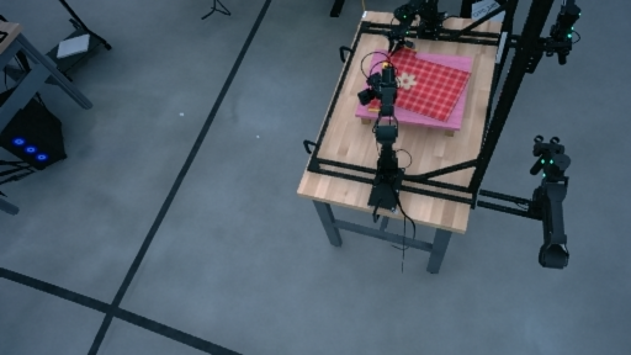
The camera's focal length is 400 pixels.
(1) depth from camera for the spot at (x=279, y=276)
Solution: 2.61 m
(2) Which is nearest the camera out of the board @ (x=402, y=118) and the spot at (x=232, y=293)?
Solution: the board @ (x=402, y=118)
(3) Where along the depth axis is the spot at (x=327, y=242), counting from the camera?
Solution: 2.66 m
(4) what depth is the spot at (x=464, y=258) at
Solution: 2.46 m
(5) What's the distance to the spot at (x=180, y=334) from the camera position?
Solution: 2.54 m
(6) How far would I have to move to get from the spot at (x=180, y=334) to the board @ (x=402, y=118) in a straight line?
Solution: 1.91 m
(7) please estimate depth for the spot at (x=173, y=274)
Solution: 2.74 m
